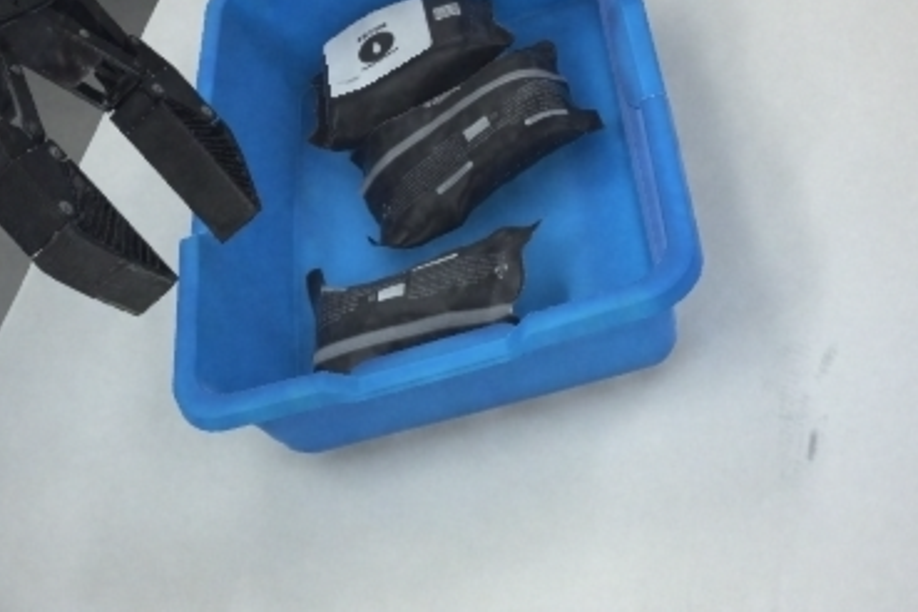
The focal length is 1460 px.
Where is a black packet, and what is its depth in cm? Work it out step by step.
Position in the image: (483, 153)
Edges: (365, 206), (571, 90)
Apparent size = sqrt((571 - 365)**2 + (206 - 90)**2) = 236 px
Real size ~ 12.5 cm
Depth = focal length * real size / apparent size = 1460 * 12.5 / 236 = 77.3 cm
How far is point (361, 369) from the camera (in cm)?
62.5
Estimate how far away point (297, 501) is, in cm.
68.3
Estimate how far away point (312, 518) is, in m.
0.674
